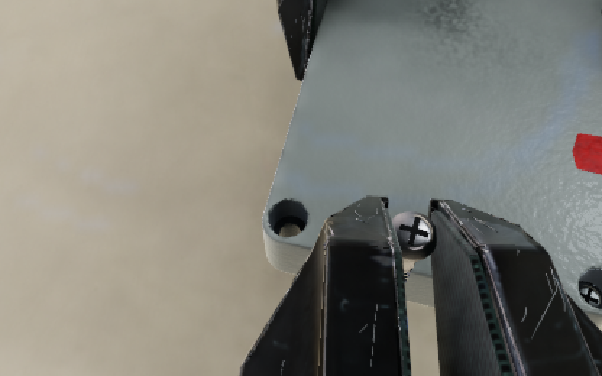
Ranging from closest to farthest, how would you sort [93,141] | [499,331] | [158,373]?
[499,331], [158,373], [93,141]

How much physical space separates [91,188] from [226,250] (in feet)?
0.169

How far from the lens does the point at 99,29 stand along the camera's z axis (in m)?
0.261

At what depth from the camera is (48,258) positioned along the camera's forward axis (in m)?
0.225

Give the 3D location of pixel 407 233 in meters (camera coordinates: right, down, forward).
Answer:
(0.015, 0.006, 0.097)

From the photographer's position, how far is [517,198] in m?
0.143

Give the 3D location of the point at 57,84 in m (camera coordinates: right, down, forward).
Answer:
(-0.089, -0.038, 0.251)

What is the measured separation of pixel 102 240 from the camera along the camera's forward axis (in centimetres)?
22.7

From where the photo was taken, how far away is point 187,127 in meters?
0.243

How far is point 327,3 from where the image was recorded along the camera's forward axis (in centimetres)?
16.5

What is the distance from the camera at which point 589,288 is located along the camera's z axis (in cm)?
14.2

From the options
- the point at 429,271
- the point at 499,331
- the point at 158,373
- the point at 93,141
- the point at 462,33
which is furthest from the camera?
the point at 93,141

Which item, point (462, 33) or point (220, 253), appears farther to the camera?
point (220, 253)

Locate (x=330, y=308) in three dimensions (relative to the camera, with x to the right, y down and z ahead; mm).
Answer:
(3, 12, 67)

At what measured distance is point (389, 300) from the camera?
68mm

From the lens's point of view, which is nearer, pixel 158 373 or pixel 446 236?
pixel 446 236

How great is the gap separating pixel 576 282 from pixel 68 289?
0.153 m

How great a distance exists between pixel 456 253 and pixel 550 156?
0.242 ft

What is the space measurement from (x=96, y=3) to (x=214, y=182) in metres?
0.092

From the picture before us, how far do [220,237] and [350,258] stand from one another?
0.157 meters

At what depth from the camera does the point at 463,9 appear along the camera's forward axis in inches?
6.42

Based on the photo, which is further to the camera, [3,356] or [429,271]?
[3,356]

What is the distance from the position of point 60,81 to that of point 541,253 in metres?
0.216
